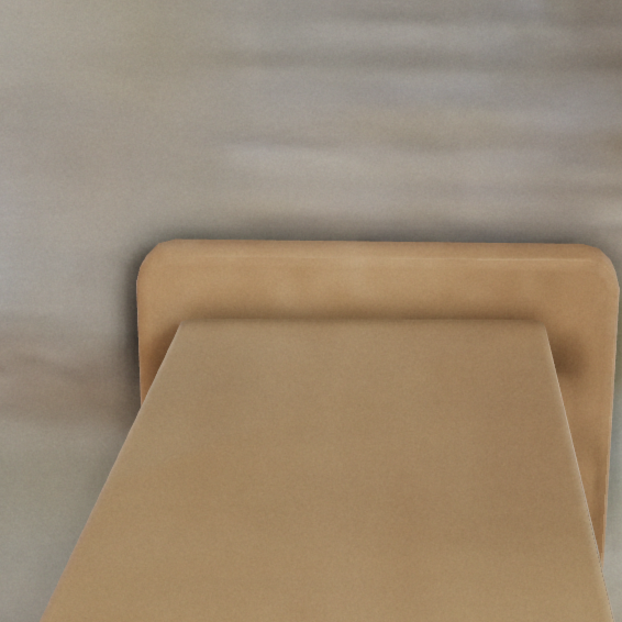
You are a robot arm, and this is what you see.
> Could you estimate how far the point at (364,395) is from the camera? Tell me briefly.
The point at (364,395) sits about 6.5 inches away.
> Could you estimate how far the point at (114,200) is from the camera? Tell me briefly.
The point at (114,200) sits about 7.8 inches away.
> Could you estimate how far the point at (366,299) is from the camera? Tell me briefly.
The point at (366,299) sits about 7.5 inches away.
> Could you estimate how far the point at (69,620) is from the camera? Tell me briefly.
The point at (69,620) sits about 4.7 inches away.
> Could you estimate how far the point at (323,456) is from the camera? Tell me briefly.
The point at (323,456) sits about 5.9 inches away.
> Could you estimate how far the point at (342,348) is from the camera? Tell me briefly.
The point at (342,348) sits about 7.1 inches away.
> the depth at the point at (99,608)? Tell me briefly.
That's 4.8 inches.
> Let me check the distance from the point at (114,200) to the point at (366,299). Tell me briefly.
1.3 inches or so.
